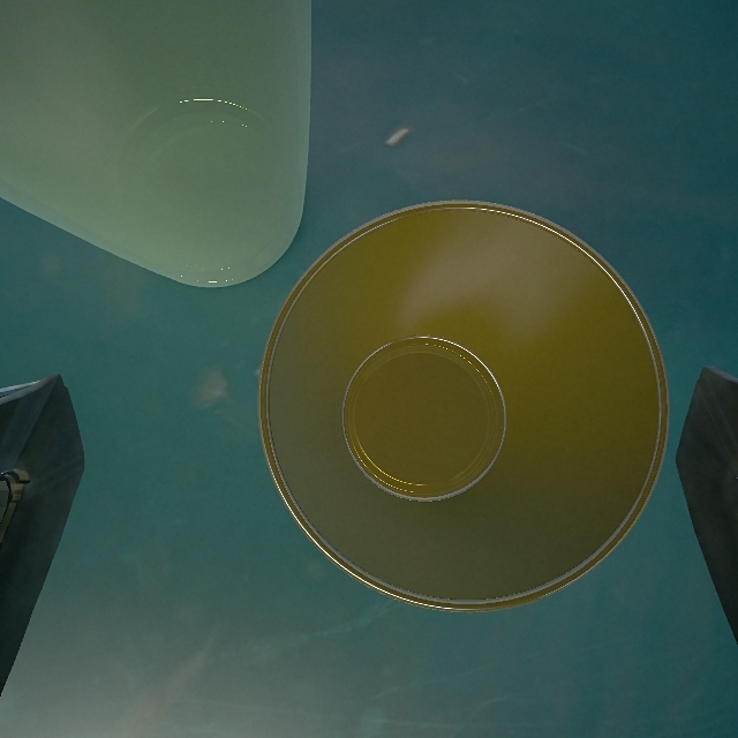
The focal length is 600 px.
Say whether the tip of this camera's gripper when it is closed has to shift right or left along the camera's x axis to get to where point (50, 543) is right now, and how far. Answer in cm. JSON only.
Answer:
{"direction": "left", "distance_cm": 4.5}

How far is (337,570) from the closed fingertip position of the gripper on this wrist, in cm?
10.7

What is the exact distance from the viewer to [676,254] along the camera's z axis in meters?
0.19

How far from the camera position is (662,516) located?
18.2 centimetres

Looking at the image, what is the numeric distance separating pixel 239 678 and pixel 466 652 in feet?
0.22

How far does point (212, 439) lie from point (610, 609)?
129mm

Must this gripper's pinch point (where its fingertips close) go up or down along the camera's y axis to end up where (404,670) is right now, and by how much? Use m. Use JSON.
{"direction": "down", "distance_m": 0.080}

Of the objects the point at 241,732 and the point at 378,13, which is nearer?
the point at 241,732

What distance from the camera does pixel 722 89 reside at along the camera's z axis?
0.20 metres

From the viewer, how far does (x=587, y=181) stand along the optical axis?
195mm

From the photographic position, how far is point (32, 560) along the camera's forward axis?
3.02 inches

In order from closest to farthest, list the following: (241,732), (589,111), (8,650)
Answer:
1. (8,650)
2. (241,732)
3. (589,111)

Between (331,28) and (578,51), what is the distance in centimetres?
8.3

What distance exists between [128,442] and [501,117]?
15.7 centimetres

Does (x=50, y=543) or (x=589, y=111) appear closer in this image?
(x=50, y=543)

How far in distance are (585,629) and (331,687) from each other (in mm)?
76

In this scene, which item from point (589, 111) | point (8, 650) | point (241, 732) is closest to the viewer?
point (8, 650)

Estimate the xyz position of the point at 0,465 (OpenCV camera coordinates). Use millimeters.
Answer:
(-42, 11, 69)

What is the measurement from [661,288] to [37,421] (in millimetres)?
179

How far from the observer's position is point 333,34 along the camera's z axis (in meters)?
0.20

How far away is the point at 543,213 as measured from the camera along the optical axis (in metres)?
0.19

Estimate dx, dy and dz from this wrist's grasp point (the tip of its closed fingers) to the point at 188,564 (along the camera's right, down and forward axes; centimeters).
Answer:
(-5.5, 5.0, 9.2)

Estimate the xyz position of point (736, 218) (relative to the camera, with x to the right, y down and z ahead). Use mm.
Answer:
(118, -48, 194)

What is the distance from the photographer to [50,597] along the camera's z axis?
17.7 centimetres

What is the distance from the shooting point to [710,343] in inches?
7.43

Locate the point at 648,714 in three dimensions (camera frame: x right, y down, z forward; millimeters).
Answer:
(81, 100, 175)

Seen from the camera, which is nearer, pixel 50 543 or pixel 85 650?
pixel 50 543
